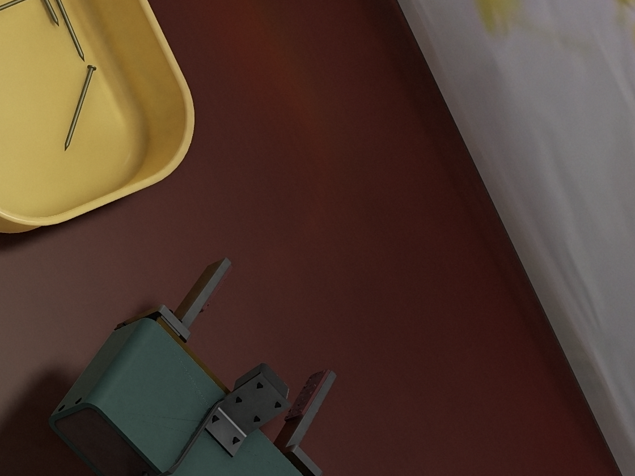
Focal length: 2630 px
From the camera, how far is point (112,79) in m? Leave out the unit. 1.67
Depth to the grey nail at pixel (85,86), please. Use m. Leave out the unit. 1.66
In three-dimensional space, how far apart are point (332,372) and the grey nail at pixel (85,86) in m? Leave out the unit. 0.24
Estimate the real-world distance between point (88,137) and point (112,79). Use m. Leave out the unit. 0.04
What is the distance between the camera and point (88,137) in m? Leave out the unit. 1.65
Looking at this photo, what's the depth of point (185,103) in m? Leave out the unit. 1.62
